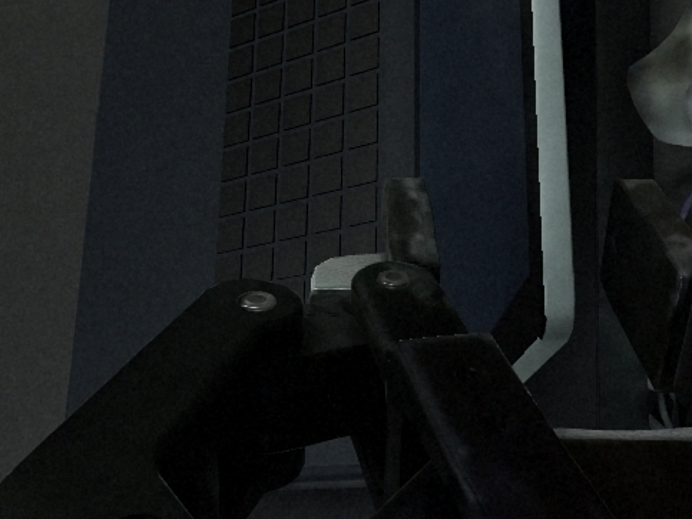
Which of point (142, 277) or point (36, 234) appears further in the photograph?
point (36, 234)

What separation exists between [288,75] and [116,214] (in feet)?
0.412

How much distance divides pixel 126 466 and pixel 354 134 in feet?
1.157

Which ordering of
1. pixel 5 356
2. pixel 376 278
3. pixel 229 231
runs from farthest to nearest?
pixel 5 356 → pixel 229 231 → pixel 376 278

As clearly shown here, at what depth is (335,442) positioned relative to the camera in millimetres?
397

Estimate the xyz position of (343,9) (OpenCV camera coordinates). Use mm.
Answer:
(-1, -122, 463)

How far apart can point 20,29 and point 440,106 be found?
2.184 ft

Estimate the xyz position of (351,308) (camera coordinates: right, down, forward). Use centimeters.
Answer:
(0.1, 0.7, 12.8)

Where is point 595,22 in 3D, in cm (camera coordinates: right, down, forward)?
(11.4, -10.9, 43.2)

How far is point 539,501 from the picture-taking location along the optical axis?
0.082 metres

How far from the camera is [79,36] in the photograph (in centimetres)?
81.3

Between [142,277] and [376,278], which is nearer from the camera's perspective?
[376,278]

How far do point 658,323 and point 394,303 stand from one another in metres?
0.048

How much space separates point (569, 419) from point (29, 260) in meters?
0.522

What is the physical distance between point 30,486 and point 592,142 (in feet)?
1.184

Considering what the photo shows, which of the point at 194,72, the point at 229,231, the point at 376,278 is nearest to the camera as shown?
the point at 376,278

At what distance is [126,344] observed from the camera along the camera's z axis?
0.483 metres

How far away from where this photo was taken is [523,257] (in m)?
0.162

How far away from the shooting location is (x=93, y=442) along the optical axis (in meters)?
0.096

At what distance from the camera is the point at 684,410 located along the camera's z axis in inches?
5.37

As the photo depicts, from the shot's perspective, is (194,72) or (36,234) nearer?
(194,72)

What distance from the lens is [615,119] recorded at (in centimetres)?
44.2

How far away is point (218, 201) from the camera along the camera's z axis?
1.558 ft
